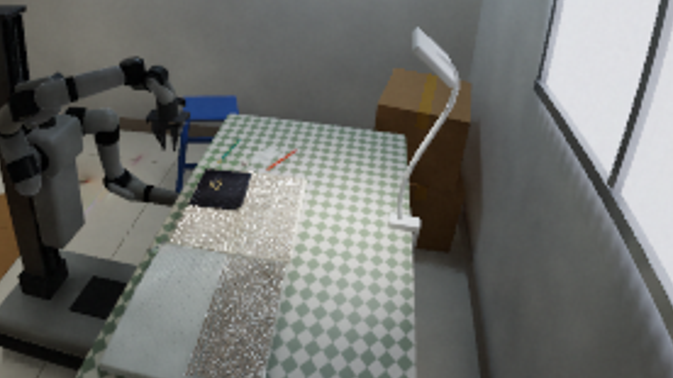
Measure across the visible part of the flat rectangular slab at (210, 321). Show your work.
Real size ≈ 31.6 cm
Edges: (129, 304), (273, 335)
Apparent size = √((273 − 129)² + (335 − 304)²) = 147 px
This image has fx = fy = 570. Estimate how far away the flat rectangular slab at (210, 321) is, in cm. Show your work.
Distance from the camera = focal length × real size / apparent size = 570 × 31.6 / 147 = 122.5 cm
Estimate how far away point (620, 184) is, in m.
1.074
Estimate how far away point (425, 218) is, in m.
2.546
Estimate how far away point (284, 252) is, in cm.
137.0
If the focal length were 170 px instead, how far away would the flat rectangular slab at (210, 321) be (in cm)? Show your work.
Distance from the camera = focal length × real size / apparent size = 170 × 31.6 / 147 = 36.5 cm
